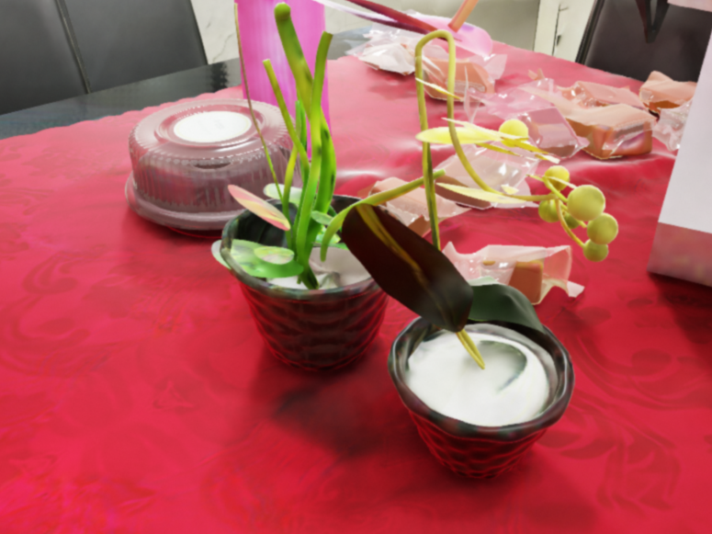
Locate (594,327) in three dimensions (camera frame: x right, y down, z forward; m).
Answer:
(0.196, 0.050, 0.585)

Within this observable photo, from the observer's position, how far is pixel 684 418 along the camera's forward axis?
0.501 meters

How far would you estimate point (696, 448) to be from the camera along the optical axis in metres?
0.477

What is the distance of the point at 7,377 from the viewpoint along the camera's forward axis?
534mm

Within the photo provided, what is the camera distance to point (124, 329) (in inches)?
22.92

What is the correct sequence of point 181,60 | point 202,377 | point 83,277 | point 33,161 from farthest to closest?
point 181,60 > point 33,161 > point 83,277 > point 202,377

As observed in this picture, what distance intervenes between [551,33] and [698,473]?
1.341 m

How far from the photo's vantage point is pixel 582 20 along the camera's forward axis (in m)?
1.652

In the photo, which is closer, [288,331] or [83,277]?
[288,331]

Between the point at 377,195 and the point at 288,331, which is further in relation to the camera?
the point at 288,331

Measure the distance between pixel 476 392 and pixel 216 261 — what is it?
320 mm

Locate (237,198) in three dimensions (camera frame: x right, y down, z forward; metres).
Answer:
(-0.080, -0.046, 0.474)

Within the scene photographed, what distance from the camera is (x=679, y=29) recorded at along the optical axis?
1.148m

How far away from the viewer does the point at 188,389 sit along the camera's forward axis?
52.3 cm

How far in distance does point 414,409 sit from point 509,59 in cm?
90.7

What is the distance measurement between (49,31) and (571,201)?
1159 mm

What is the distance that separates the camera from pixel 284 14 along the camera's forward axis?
1.427ft
